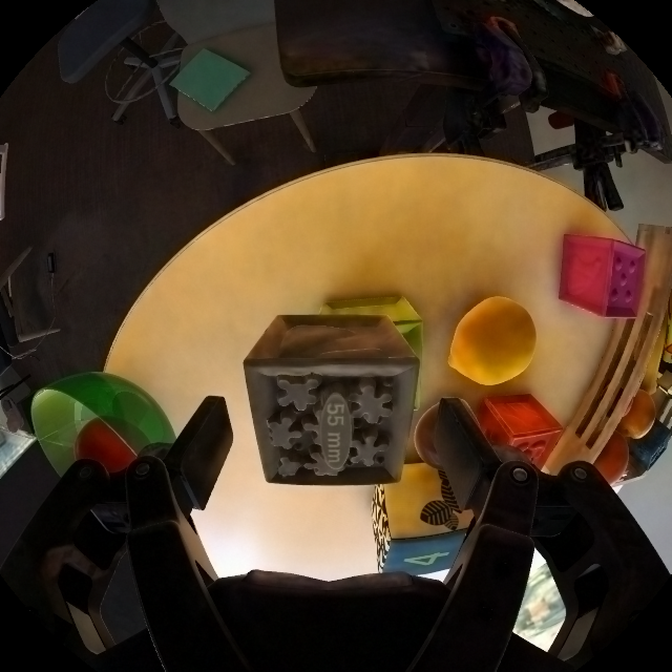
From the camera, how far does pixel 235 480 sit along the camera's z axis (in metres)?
0.247

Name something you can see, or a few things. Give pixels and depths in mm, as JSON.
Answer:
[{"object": "swivel chair", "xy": [164, 92], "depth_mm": 782}, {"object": "hollow block", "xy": [324, 432], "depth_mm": 92}, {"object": "yellow lemon", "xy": [496, 321], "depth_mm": 148}, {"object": "green folder", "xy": [208, 87], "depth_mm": 577}]

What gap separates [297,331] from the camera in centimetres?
11.5

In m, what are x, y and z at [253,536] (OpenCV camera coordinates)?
(-0.104, 0.252, 0.286)

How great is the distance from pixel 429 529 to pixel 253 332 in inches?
7.59

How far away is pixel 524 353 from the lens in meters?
0.144

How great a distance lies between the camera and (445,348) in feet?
0.652

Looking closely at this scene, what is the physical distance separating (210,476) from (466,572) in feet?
0.258

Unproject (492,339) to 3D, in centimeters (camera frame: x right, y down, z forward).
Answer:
(9.0, 0.2, 14.6)

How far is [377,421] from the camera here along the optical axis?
0.091 m

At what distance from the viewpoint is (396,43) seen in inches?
5.58

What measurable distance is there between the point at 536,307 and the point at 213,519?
0.407 metres

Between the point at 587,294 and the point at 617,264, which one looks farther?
the point at 587,294

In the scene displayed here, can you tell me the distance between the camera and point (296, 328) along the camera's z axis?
11.9cm

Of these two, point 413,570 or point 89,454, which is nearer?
point 89,454

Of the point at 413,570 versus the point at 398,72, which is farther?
the point at 413,570

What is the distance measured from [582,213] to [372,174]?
0.604ft

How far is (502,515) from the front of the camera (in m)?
0.044
